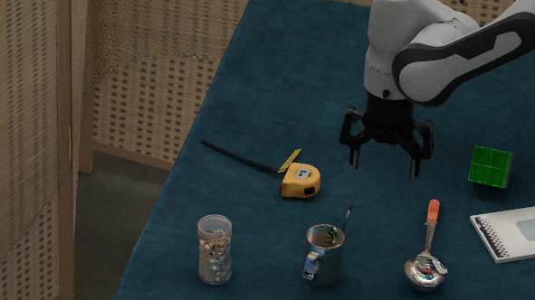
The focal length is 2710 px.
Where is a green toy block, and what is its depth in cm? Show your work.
Location: (488, 172)
Endpoints: (471, 162), (508, 170)
Apparent span = √((508 − 471)² + (170 − 162)²) = 38 px
Actual span ≈ 6.5 cm
Depth = focal length × actual span / apparent span = 2710 × 6.5 / 38 = 463.6 cm
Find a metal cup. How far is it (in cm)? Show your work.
Location: (328, 243)
Endpoints: (306, 241), (344, 246)
Apparent span = √((344 − 306)² + (246 − 241)²) = 38 px
Actual span ≈ 6.4 cm
Depth = focal length × actual span / apparent span = 2710 × 6.4 / 38 = 456.4 cm
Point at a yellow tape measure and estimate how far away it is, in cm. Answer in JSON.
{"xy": [307, 183], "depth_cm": 458.1}
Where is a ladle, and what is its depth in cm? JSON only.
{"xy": [425, 264], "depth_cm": 443.1}
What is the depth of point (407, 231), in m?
4.54
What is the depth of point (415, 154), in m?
4.24
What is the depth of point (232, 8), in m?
5.55
